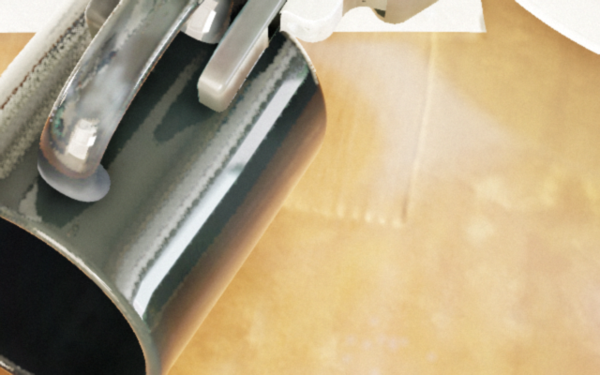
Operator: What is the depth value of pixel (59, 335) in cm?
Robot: About 52.8 cm from the camera.
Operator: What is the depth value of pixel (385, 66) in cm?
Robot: About 60.2 cm from the camera.
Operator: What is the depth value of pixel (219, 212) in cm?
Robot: About 48.6 cm from the camera.
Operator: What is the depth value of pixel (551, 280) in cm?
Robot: About 57.2 cm from the camera.
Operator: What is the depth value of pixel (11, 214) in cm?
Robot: About 45.7 cm from the camera.
